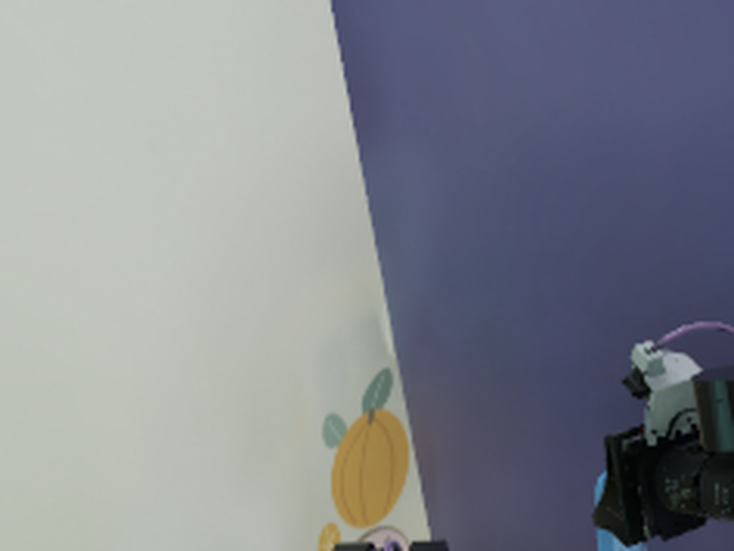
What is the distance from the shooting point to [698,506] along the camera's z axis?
1.201m

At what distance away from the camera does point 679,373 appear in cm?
124.6

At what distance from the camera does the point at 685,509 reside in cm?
121.9

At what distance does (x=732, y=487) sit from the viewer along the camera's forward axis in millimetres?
1132
